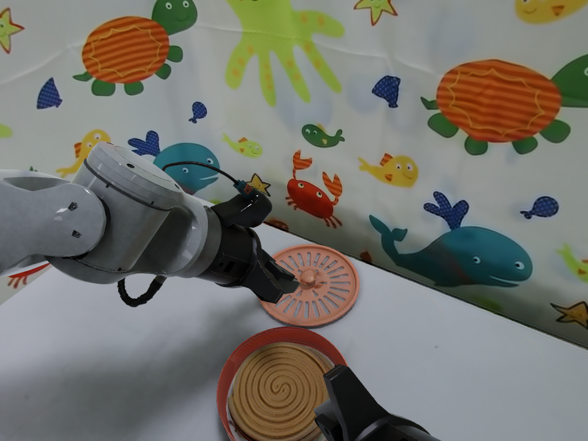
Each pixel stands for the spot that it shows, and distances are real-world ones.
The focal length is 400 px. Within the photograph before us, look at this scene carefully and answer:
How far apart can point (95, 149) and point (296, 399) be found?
1.101 feet

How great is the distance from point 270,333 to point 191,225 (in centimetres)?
22.4

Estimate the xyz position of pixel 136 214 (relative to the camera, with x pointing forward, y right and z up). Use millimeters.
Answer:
(302, -119, 5)

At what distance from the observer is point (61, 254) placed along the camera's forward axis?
0.920 feet

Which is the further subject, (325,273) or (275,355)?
(325,273)

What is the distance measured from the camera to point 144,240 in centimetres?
32.4

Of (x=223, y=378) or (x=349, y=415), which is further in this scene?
(x=223, y=378)

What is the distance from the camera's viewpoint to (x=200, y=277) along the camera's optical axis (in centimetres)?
40.4

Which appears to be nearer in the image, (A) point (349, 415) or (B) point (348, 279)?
(A) point (349, 415)

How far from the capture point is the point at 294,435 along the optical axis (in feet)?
1.394

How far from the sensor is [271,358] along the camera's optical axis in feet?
1.613

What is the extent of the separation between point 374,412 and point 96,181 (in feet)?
0.823

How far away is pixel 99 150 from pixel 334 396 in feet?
0.792

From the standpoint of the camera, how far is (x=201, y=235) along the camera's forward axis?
358 millimetres

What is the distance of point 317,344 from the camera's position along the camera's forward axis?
52.1cm

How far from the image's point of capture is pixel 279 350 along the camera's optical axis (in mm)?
499

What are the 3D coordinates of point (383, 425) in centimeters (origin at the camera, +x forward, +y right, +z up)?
(25.2, 5.7, -12.9)

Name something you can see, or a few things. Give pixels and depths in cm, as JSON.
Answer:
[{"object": "pink slotted lid", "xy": [310, 278], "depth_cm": 61.2}]
